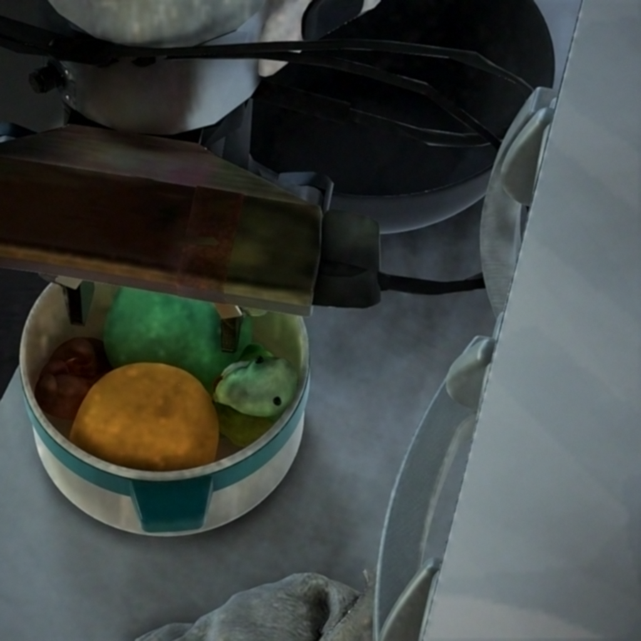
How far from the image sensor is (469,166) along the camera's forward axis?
1.20m

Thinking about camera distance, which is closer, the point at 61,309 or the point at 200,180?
the point at 200,180

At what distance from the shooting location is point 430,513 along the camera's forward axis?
70.0cm

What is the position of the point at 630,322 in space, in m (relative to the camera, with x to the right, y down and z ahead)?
(0.074, 0.000, 0.599)

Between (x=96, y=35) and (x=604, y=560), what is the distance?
38.1cm

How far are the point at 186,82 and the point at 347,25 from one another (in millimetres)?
351

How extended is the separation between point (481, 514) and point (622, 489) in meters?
0.03

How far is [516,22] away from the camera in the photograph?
1195 millimetres

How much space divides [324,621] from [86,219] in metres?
0.22

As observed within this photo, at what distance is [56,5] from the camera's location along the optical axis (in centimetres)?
88.4

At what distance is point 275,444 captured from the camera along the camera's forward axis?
3.445 ft

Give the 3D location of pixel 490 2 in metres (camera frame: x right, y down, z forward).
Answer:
(0.082, -0.153, 1.206)

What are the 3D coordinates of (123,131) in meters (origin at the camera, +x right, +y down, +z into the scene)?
(-0.072, -0.069, 0.916)

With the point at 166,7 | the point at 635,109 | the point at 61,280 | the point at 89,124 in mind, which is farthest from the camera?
the point at 61,280

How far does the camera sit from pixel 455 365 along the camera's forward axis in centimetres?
64.9

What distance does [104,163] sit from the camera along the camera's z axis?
2.962ft

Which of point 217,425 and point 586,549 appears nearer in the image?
point 586,549

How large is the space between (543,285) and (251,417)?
18.67 inches

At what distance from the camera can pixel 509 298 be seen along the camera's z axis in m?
0.60

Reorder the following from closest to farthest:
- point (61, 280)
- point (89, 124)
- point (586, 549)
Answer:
point (586, 549), point (89, 124), point (61, 280)

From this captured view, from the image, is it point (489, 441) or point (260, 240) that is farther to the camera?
point (260, 240)

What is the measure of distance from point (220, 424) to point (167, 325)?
1.91 inches

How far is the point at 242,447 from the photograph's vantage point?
3.629ft
